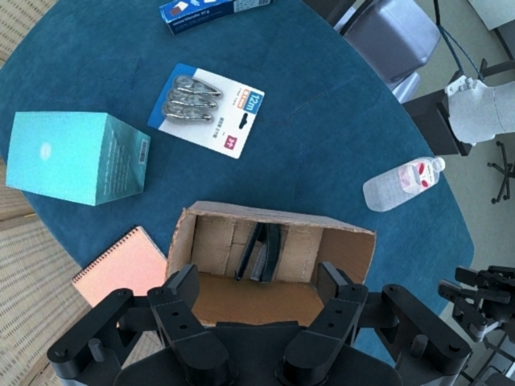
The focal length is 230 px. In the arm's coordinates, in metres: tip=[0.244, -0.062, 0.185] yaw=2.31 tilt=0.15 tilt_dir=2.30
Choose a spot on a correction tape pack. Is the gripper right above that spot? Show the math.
Correction tape pack: pixel (203, 107)
Where the gripper would land: (236, 217)
Gap right in the picture: about -0.048 m
Gap up in the picture: about 0.174 m
Picture right, in the arm's axes = (cos(yaw), sin(yaw)) = (cos(2.31), sin(2.31)) = (-0.674, 0.739)
Picture up, in the arm's axes = (-sin(yaw), cos(yaw)) = (-0.739, -0.674)
Move = gap right * picture right + gap up * picture up = -0.048 * (-0.674, 0.739) + 0.174 * (-0.739, -0.674) = (-0.096, -0.153) m
Target = tip + move = (0.244, -0.062) + (-0.096, -0.153) = (0.148, -0.215) m
Length of the move = sqrt((-0.096)^2 + (-0.153)^2) = 0.181 m
Lined up (within 0.02 m)? 0.181 >= 0.02, so no
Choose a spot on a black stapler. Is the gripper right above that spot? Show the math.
Black stapler: pixel (265, 275)
Where the gripper would land: (236, 217)
Gap right in the picture: about 0.041 m
Gap up in the picture: about -0.092 m
Picture right, in the arm's axes = (cos(yaw), sin(yaw)) = (cos(2.31), sin(2.31)) = (-0.674, 0.739)
Picture up, in the arm's axes = (-sin(yaw), cos(yaw)) = (-0.739, -0.674)
Move = gap right * picture right + gap up * picture up = 0.041 * (-0.674, 0.739) + (-0.092) * (-0.739, -0.674) = (0.040, 0.092) m
Target = tip + move = (0.244, -0.062) + (0.040, 0.092) = (0.284, 0.030) m
Length of the move = sqrt(0.040^2 + 0.092^2) = 0.100 m
Lined up (within 0.02 m)? 0.100 >= 0.02, so no
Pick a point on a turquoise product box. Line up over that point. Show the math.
Turquoise product box: pixel (85, 144)
Where the gripper would land: (236, 217)
Gap right in the picture: about -0.166 m
Gap up in the picture: about 0.104 m
Picture right, in the arm's axes = (cos(yaw), sin(yaw)) = (cos(2.31), sin(2.31)) = (-0.674, 0.739)
Picture up, in the arm's axes = (-sin(yaw), cos(yaw)) = (-0.739, -0.674)
Move = gap right * picture right + gap up * picture up = -0.166 * (-0.674, 0.739) + 0.104 * (-0.739, -0.674) = (0.035, -0.193) m
Target = tip + move = (0.244, -0.062) + (0.035, -0.193) = (0.279, -0.255) m
Length of the move = sqrt(0.035^2 + (-0.193)^2) = 0.196 m
Lined up before the move (within 0.02 m)? 0.196 >= 0.02, so no
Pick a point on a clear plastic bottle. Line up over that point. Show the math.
Clear plastic bottle: pixel (388, 195)
Where the gripper would land: (236, 217)
Gap right in the picture: about 0.251 m
Gap up in the picture: about 0.031 m
Picture right, in the arm's axes = (cos(yaw), sin(yaw)) = (cos(2.31), sin(2.31)) = (-0.674, 0.739)
Picture up, in the arm's axes = (-sin(yaw), cos(yaw)) = (-0.739, -0.674)
Move = gap right * picture right + gap up * picture up = 0.251 * (-0.674, 0.739) + 0.031 * (-0.739, -0.674) = (-0.192, 0.165) m
Target = tip + move = (0.244, -0.062) + (-0.192, 0.165) = (0.052, 0.103) m
Length of the move = sqrt((-0.192)^2 + 0.165^2) = 0.253 m
Lined up before the move (within 0.02 m)? 0.253 >= 0.02, so no
